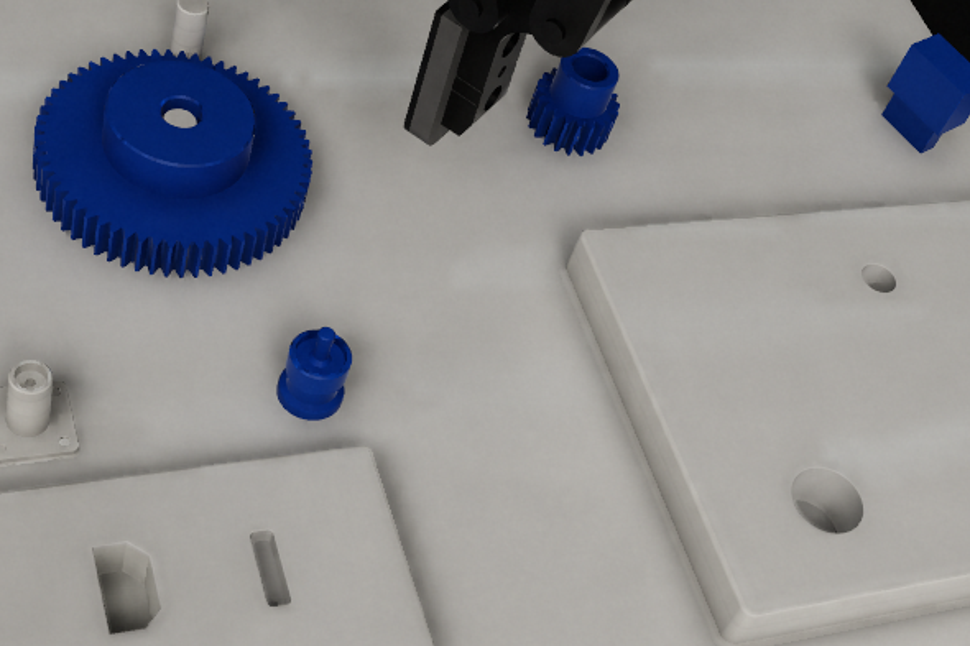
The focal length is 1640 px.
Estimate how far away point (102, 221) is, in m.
0.356
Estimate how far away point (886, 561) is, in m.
0.355
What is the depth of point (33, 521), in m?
0.311
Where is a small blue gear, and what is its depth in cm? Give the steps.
Position in the image: (581, 106)
Opposite edges: (556, 151), (596, 51)
Size in pixels = √((596 − 556)² + (151 − 51)²) = 108 px
Physical size ≈ 2.7 cm
Distance from the camera = focal length × physical size / size in pixels = 1640 × 2.7 / 108 = 41.0 cm
